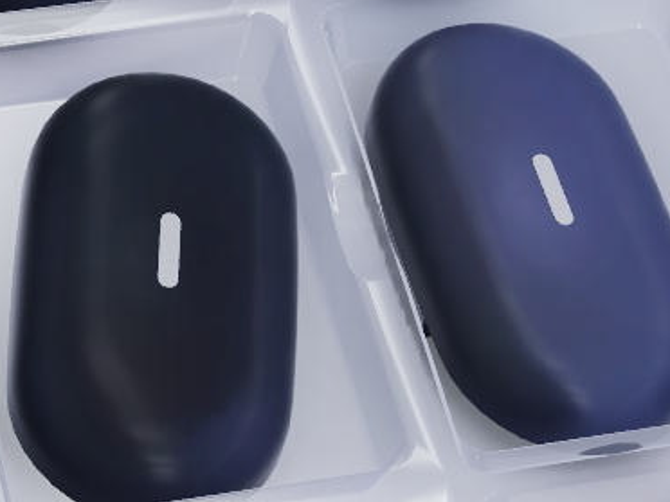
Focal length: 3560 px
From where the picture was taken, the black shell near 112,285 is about five hundred fifty-six millimetres away.
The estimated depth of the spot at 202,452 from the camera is five hundred forty-three millimetres.
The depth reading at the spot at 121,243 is five hundred sixty-one millimetres.
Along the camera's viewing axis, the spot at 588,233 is five hundred seventy-three millimetres out.
